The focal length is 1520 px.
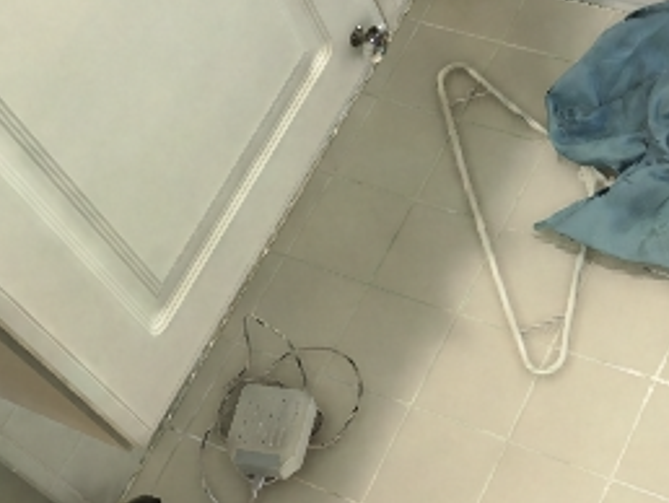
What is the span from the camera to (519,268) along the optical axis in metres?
1.576

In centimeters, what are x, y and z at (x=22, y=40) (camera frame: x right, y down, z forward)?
(-16.9, -11.6, 84.9)

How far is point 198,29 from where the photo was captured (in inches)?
38.44

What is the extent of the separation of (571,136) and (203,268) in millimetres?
671

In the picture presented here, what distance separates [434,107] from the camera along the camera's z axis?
1.718 m

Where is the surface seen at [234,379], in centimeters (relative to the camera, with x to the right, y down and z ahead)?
(-10.3, 13.4, 161.8)

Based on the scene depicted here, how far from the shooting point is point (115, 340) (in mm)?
997

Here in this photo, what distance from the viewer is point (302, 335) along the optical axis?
1.622 m

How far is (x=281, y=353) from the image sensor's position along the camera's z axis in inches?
63.74

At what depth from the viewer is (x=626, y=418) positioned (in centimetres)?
145.4

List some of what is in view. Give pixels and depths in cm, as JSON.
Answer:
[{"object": "blue cloth", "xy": [641, 99], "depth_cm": 160.4}]

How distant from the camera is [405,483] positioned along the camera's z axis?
149.7 centimetres
